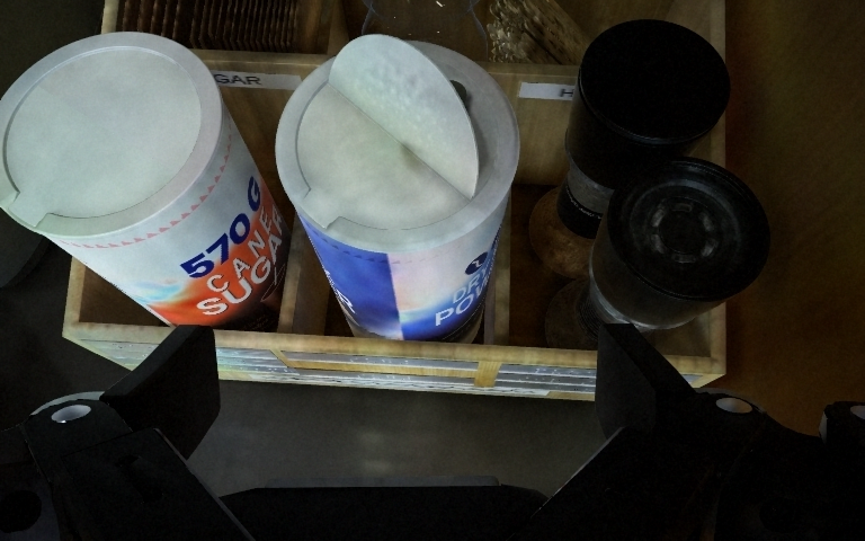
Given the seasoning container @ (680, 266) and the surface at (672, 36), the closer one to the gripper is the seasoning container @ (680, 266).
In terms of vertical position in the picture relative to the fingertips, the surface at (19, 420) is further down.
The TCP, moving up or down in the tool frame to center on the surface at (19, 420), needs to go 12.4 cm down.
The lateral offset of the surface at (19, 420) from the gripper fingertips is 22.7 cm left.
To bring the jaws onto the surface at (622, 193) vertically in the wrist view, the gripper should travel 2.0 cm up.
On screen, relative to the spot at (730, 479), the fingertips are higher.
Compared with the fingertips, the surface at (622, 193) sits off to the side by 7.6 cm right.
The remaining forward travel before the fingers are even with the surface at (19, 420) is 17.7 cm.
